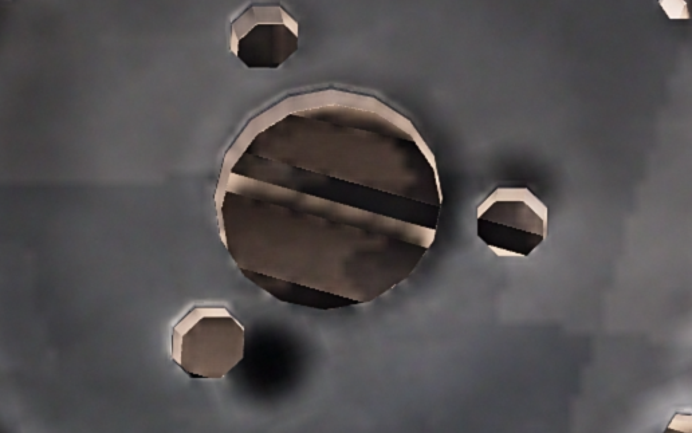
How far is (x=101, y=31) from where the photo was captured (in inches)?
4.18

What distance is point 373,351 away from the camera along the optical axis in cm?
9.9

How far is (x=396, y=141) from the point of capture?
143mm

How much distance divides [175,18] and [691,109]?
0.124ft

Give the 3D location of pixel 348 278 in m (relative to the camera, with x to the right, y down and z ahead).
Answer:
(0.000, 0.006, 0.140)

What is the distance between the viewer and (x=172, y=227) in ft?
0.336

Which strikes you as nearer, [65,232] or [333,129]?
[65,232]

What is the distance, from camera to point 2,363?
0.101 metres

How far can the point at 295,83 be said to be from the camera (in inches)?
4.11

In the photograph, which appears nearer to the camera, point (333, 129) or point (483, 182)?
point (483, 182)

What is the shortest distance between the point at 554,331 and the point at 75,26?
4.1 centimetres

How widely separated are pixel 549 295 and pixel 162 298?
2.6 centimetres

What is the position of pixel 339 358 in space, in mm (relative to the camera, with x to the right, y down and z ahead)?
(0, 10, 99)

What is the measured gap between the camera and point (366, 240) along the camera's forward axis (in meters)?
0.140

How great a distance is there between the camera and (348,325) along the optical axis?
0.100 metres

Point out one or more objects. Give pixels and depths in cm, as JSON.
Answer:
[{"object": "grey sprocket", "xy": [98, 36], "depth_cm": 10.6}]

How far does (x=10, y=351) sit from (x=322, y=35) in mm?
31
